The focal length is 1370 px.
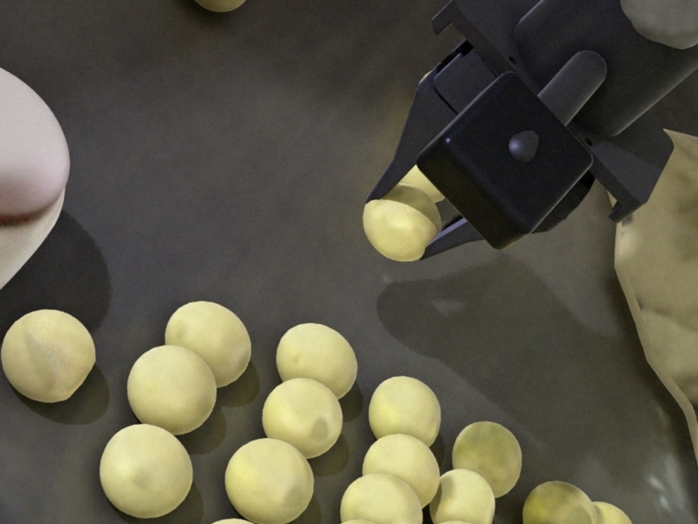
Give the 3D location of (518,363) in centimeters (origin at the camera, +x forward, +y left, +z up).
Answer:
(66.6, -8.2, -4.9)

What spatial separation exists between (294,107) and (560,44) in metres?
0.199

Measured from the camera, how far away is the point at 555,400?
66.9cm

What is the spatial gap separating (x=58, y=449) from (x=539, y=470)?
9.75 inches

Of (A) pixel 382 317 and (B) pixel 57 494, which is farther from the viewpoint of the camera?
(A) pixel 382 317

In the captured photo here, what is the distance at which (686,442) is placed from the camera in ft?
2.372

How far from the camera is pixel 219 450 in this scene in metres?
0.520

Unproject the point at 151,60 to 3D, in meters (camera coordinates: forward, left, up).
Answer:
(0.611, 0.088, 0.090)

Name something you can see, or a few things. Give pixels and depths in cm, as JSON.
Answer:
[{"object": "yellow dough ball", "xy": [408, 231], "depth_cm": 55.7}]

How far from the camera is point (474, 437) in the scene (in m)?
0.587

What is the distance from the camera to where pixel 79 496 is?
47.1 cm

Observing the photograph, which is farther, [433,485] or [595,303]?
[595,303]

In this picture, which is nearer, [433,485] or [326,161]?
[433,485]

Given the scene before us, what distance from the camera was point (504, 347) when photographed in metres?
0.666

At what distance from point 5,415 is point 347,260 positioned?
20.2 cm

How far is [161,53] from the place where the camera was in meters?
0.618

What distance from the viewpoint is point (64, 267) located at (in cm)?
51.9

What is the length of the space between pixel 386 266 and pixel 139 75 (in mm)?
143
